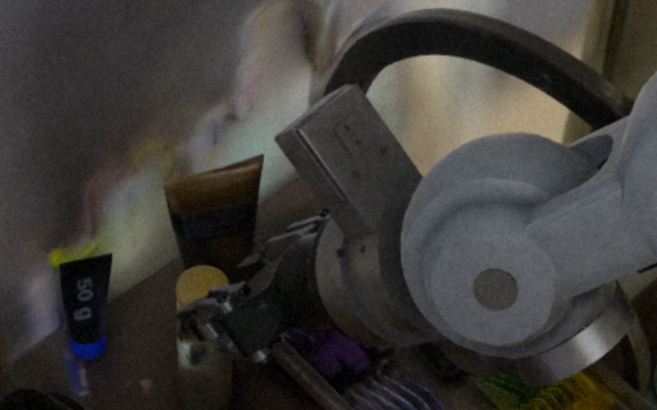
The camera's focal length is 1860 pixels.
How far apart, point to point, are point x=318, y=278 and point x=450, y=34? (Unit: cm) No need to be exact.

About 24 cm apart.

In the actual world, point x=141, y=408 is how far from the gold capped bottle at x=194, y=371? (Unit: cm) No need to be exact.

Somewhere around 6 cm.

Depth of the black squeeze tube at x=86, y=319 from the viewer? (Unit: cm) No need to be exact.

Maybe 113 cm.

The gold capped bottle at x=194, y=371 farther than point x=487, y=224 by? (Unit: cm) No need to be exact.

My estimate is 33 cm.

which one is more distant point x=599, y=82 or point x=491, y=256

It would be point x=599, y=82.

